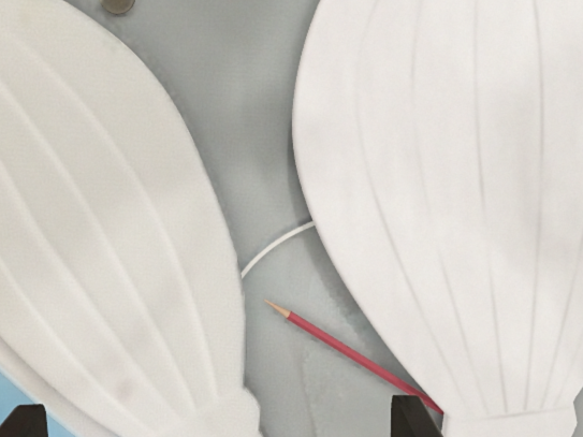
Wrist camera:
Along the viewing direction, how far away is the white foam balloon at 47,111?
Somewhere near 33.8 cm.
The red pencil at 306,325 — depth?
Depth: 37.6 cm.
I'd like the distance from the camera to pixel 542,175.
Looks like 36.3 cm.
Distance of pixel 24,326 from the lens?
It's about 35.1 cm away.
